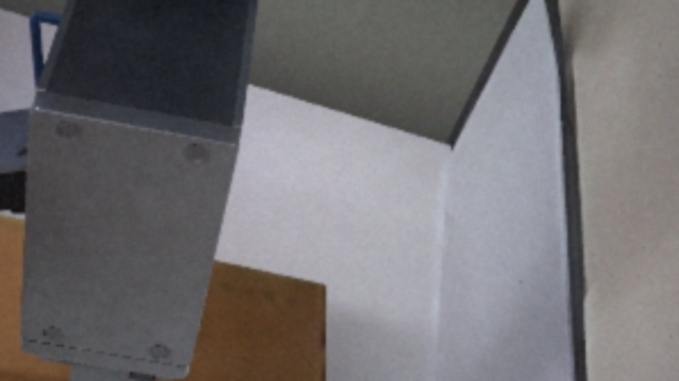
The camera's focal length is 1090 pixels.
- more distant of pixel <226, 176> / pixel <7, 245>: pixel <7, 245>
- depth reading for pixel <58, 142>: 224 mm
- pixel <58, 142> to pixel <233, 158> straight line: 37 mm
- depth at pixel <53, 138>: 223 mm
